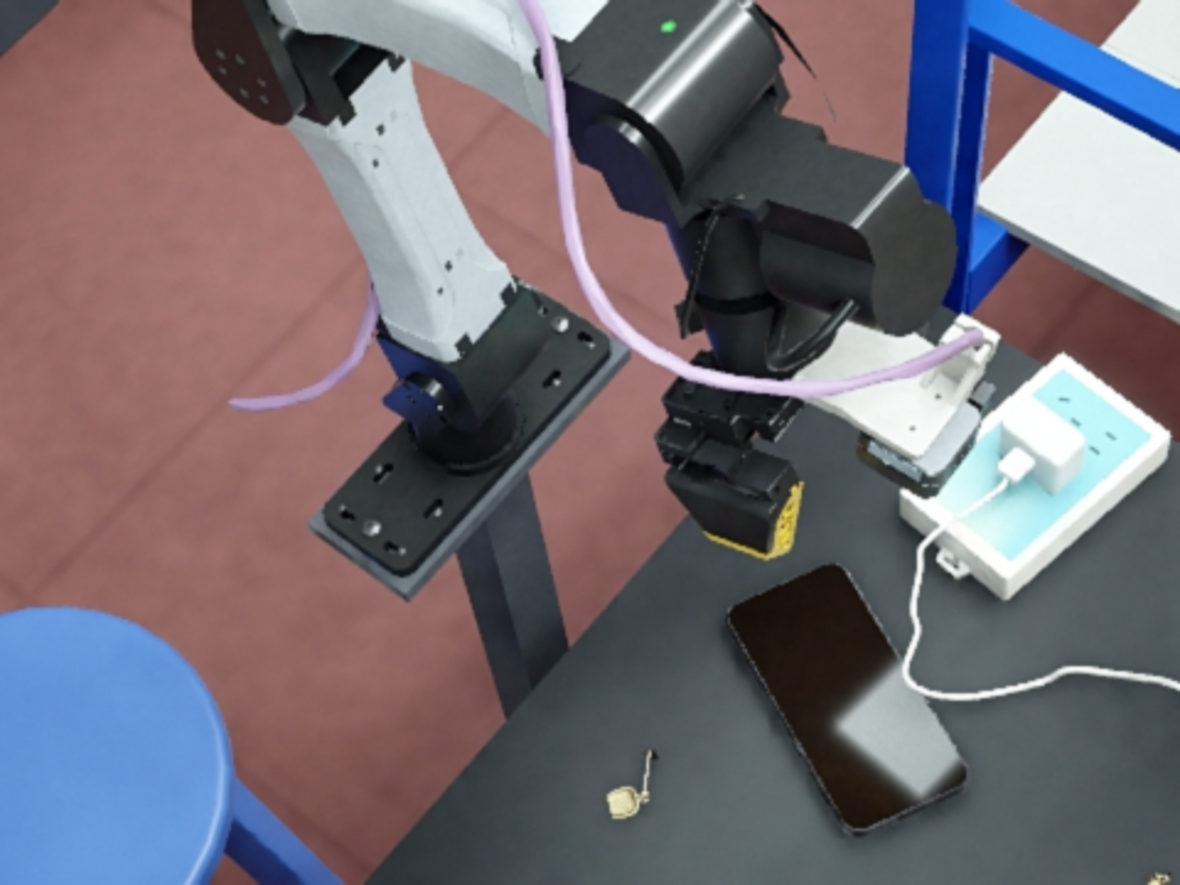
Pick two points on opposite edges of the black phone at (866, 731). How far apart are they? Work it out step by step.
Physical size: about 15.4 cm
Endpoints: (781, 583), (914, 814)
Size in the image = sqrt((914 - 781)^2 + (814 - 583)^2) = 267 px
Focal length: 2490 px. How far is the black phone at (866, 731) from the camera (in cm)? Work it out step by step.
Distance = focal length * physical size / size in the image = 2490 * 15.4 / 267 = 143.6 cm
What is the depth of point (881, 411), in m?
1.079
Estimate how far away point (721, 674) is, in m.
1.414
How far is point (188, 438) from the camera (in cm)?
244.5
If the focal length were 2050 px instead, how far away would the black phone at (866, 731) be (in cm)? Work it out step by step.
Distance = focal length * physical size / size in the image = 2050 * 15.4 / 267 = 118.2 cm
